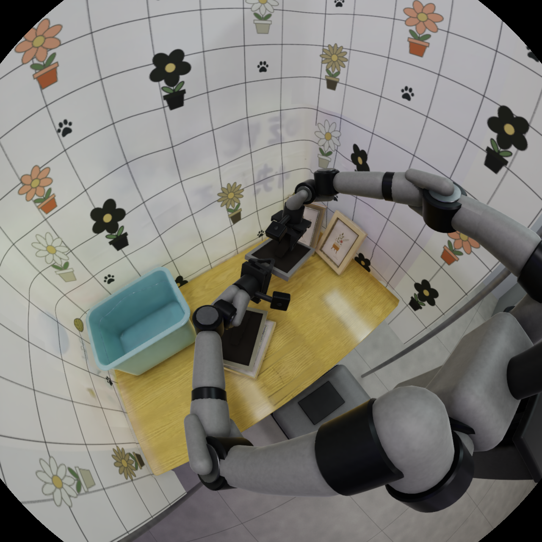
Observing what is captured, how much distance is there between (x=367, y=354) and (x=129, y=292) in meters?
1.39

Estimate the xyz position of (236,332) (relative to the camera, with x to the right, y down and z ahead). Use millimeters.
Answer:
(-102, 183, 682)

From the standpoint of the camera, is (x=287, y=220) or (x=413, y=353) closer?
(x=287, y=220)

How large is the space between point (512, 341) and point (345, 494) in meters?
0.28

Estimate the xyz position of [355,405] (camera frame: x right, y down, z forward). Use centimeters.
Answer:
(43.8, 69.2, 102.4)

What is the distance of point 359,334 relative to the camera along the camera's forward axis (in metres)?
0.71

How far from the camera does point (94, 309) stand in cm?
56.3

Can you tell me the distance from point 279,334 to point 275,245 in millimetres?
281

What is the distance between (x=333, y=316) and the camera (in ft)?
2.47

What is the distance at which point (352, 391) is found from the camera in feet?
3.50

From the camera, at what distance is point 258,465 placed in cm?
19.8

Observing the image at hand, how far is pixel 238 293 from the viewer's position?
1.733ft

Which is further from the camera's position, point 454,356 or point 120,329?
point 120,329

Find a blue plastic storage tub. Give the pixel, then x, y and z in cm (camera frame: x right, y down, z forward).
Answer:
[132, 332], at (-48.1, 21.3, 70.2)

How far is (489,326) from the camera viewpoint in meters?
0.23

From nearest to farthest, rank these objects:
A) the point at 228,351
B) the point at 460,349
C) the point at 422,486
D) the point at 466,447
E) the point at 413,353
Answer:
the point at 422,486, the point at 466,447, the point at 460,349, the point at 228,351, the point at 413,353

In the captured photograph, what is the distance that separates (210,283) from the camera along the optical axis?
826 millimetres

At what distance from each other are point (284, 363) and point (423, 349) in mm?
1297
